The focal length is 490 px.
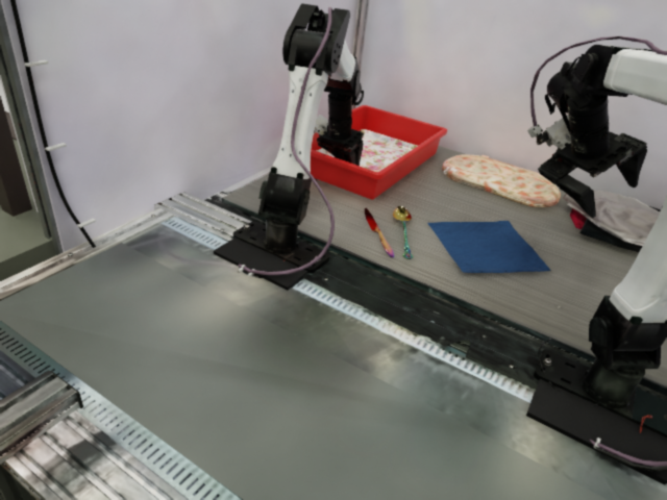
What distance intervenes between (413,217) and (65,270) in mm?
729

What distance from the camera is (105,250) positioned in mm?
930

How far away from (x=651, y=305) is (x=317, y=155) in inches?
31.22

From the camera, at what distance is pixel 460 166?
136.2 centimetres

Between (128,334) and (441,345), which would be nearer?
(128,334)

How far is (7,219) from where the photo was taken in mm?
981

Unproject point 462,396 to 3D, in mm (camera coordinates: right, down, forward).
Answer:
(188, 214, 720)

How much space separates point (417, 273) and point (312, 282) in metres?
0.215

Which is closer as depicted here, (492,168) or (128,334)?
(128,334)

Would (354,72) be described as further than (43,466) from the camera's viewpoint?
Yes

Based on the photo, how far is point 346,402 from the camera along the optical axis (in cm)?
69.1

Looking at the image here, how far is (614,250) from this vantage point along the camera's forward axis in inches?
43.92

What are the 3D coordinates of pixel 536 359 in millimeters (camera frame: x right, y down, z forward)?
(327, 177, 795)

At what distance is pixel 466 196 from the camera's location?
4.176 feet

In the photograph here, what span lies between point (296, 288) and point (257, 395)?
0.823 feet

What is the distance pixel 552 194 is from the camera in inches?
50.09

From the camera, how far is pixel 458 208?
121.1 cm
